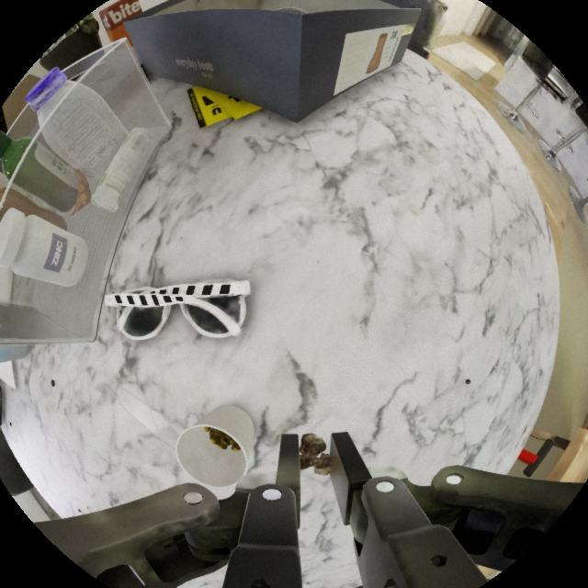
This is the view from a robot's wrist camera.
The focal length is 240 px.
Q: Does the point at (x=429, y=102) lie farther from the camera than the point at (x=119, y=289)?
A: yes
Q: How far is the point at (x=460, y=378) from the white patterned sunglasses at (x=213, y=318) in cm?
A: 21.4 cm
Q: Say whether the yellow packet at (x=200, y=96) sits closer to the lens than the point at (x=295, y=415) does.
A: no
Q: Say the depth of the small translucent cup at (x=225, y=454). Report lengths in cm.
A: 14.8 cm
Q: Distance of the white patterned sunglasses at (x=213, y=318) from the lens in cm?
A: 16.8 cm
Q: At what distance from the camera does the point at (x=460, y=378) appear in cm?
A: 16.6 cm
Q: Find the depth of the point at (x=311, y=229). Report lengths in cm.
A: 18.3 cm
